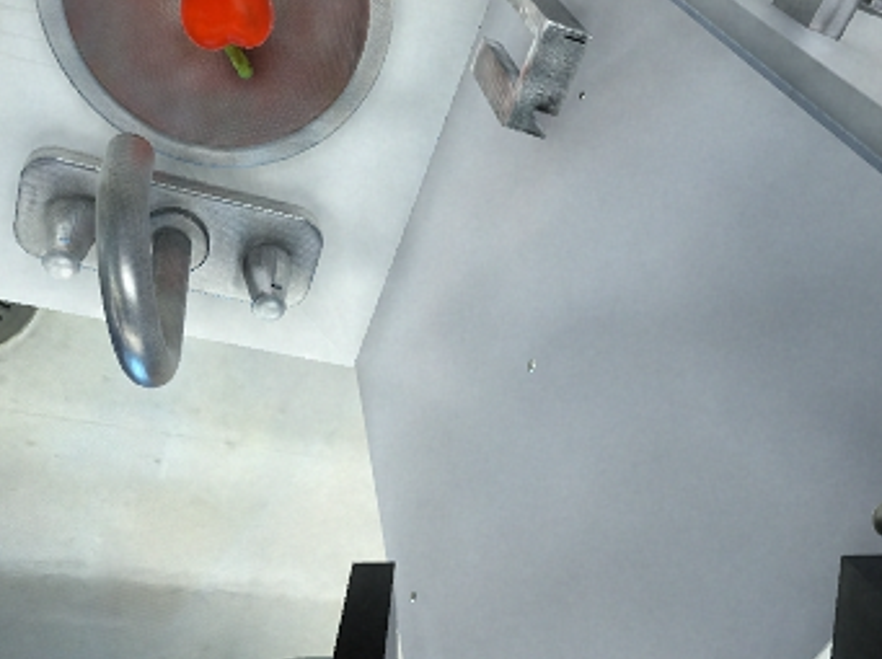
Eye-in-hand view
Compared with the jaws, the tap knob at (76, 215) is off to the left.
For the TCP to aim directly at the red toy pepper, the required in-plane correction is 14.5 cm left and 13.3 cm up.
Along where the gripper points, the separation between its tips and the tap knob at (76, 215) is 32.0 cm.
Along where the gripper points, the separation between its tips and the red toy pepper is 35.3 cm.
